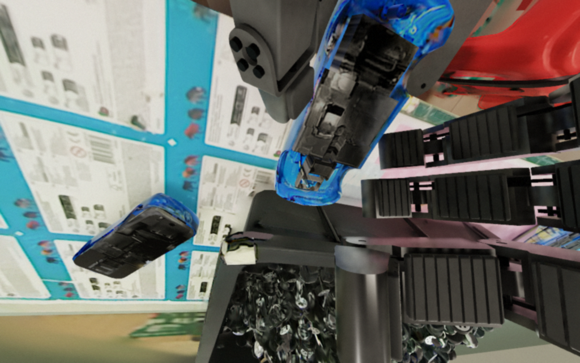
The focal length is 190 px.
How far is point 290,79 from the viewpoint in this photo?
79 mm

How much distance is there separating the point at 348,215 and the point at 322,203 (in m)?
0.084

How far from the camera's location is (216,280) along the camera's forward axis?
142 millimetres

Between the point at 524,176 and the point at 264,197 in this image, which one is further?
the point at 264,197

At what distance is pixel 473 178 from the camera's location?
0.298 feet

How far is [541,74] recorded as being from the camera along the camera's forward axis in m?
0.456

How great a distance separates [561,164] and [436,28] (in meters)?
0.081

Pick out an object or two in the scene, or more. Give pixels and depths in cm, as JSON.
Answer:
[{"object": "black wheel axle", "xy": [457, 340], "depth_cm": 25.6}]

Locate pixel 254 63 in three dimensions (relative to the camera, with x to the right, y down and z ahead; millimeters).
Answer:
(-13, -42, 68)

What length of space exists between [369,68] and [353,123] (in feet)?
0.094

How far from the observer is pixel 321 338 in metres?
0.256

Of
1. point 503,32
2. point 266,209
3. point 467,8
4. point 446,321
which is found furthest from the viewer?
point 503,32

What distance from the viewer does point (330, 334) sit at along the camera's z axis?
25.3cm

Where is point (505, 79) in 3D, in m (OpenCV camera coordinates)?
(0.623, -0.294, 0.556)

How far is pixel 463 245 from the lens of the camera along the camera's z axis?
6.9 centimetres

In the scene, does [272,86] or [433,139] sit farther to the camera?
[433,139]

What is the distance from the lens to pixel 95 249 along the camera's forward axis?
18.9cm

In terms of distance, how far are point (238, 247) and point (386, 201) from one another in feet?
0.305
